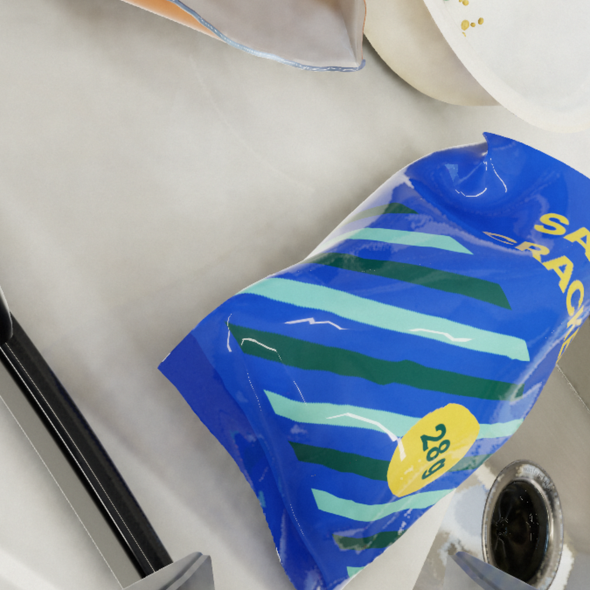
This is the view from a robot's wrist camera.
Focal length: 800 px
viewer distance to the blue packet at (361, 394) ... 0.21 metres.
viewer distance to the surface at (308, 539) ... 0.23 metres.
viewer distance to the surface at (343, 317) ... 0.20 metres.
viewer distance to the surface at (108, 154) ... 0.23 metres.
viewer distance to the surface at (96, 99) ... 0.23 metres.
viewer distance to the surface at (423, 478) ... 0.24 metres.
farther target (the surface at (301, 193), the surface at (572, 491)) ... The surface at (572, 491).
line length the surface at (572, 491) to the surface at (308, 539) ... 0.51 metres.
